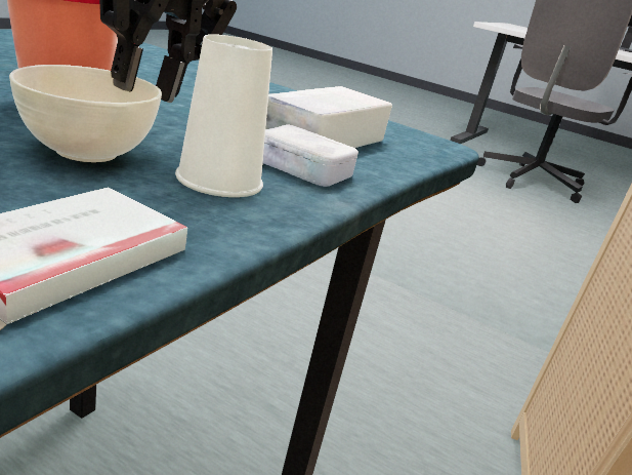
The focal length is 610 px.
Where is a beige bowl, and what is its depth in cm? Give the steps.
Position in the image: (106, 132)
Endpoints: (15, 104), (153, 124)
Size in the image = √((153 − 15)² + (124 − 104)²) = 139 px
Real size ≈ 10.6 cm
Depth = focal length × real size ÷ size in the image = 610 × 10.6 ÷ 139 = 46.5 cm
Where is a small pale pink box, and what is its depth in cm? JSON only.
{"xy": [290, 142], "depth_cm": 56.6}
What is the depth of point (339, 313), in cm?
83.2
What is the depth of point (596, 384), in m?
1.068
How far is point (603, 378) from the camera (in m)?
1.045
